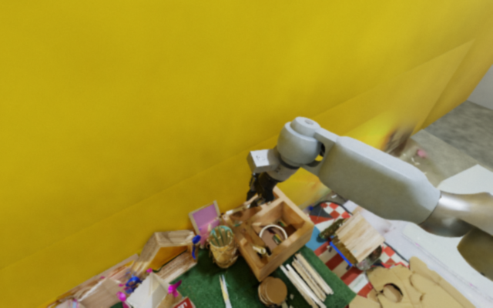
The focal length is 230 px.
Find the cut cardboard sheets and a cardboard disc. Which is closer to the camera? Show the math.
Cut cardboard sheets: at (413, 301), depth ≈ 83.2 cm
Cardboard disc: at (276, 285), depth ≈ 62.6 cm
Depths: 62.6 < 83.2
Closer: cardboard disc
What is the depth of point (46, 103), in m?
0.315
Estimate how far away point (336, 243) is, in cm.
90.5
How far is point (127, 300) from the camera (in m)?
0.536
